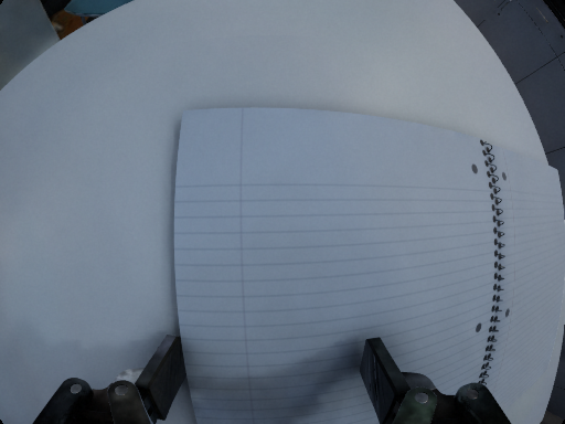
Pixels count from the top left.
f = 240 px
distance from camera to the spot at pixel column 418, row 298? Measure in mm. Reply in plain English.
About 110 mm.
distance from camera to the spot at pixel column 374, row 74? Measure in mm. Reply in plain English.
About 133 mm.
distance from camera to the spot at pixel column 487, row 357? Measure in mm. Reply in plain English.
About 114 mm.
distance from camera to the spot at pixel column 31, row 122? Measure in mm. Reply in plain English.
About 102 mm.
